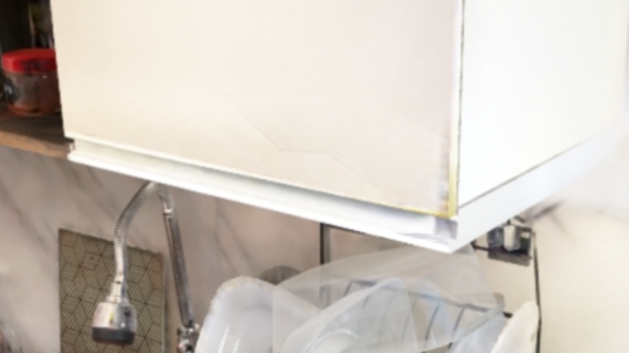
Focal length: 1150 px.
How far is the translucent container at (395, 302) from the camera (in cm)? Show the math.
Real size ≈ 21.8 cm
Endpoints: (272, 323), (491, 287)
Apparent size = √((491 - 272)² + (323 - 287)²) = 222 px
Depth = focal length × real size / apparent size = 1150 × 21.8 / 222 = 112.9 cm
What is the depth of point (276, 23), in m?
0.88
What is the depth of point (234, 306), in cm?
118.5
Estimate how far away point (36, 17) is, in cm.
133.6
